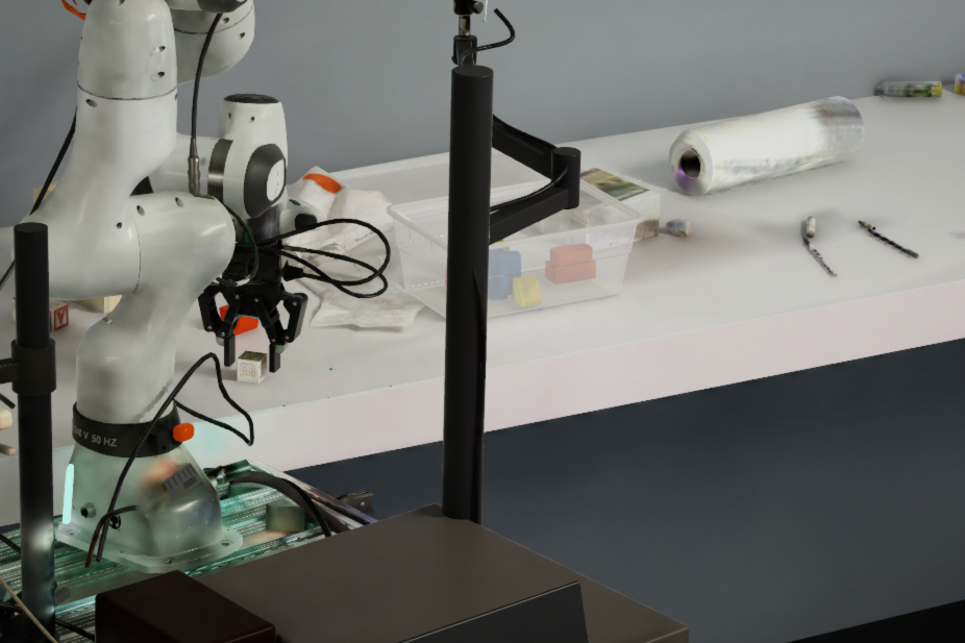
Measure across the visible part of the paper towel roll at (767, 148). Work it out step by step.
Physical span ≈ 9.7 cm
Edge pixels: (759, 113), (774, 176)
Span in pixels = √((774 - 759)² + (176 - 113)²) = 65 px
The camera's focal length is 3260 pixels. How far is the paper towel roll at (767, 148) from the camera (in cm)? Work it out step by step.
Distance from the camera = focal length · physical span / span in pixels = 3260 · 9.7 / 65 = 486.5 cm
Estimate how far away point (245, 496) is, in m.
3.869
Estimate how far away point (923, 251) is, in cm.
459.7
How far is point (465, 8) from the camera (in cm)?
409.5
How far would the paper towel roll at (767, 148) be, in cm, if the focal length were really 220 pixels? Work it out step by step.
Distance from the camera = focal length · physical span / span in pixels = 220 · 9.7 / 65 = 32.8 cm
